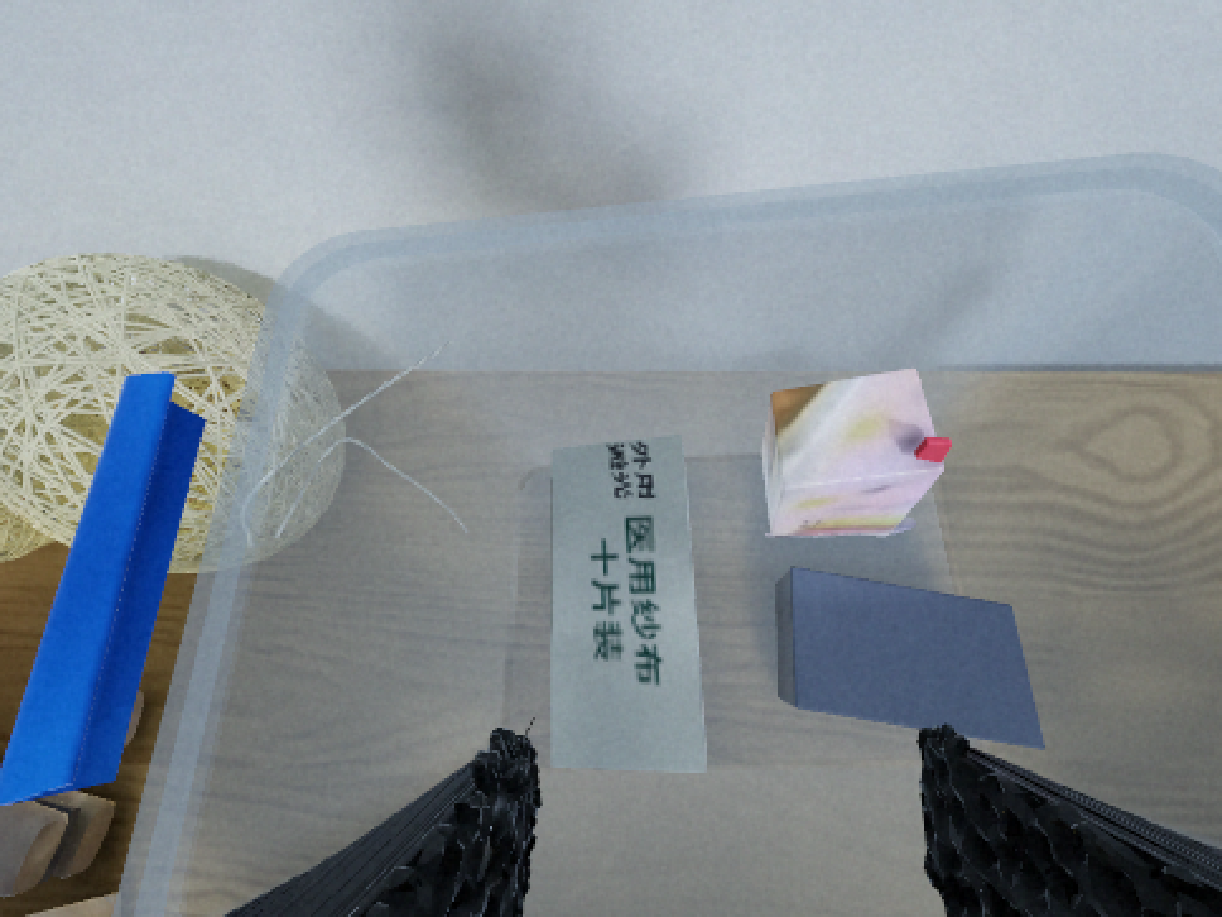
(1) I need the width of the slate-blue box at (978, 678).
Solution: roughly 1.8 inches
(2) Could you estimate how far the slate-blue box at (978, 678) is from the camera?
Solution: roughly 7.0 inches
